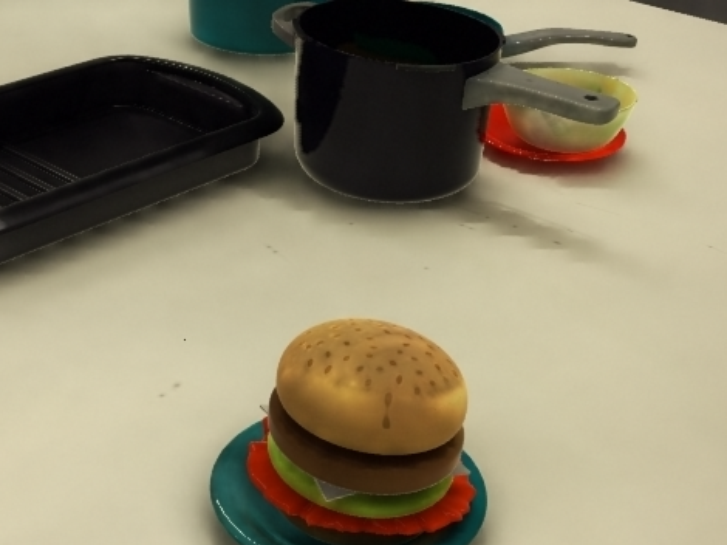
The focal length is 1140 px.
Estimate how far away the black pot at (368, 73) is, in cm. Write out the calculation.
True span ≈ 17.2 cm
Edge pixels: (294, 101), (619, 101)
Span in pixels = 619 - 294 = 325 px
Depth = focal length · true span / span in pixels = 1140 · 17.2 / 325 = 60.3 cm
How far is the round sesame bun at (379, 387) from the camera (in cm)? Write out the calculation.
True span ≈ 6.4 cm
Edge pixels: (278, 362), (466, 410)
Span in pixels = √((466 - 278)² + (410 - 362)²) = 194 px
Depth = focal length · true span / span in pixels = 1140 · 6.4 / 194 = 37.6 cm
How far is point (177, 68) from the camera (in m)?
0.709
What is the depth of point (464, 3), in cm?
96.6
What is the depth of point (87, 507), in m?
0.412
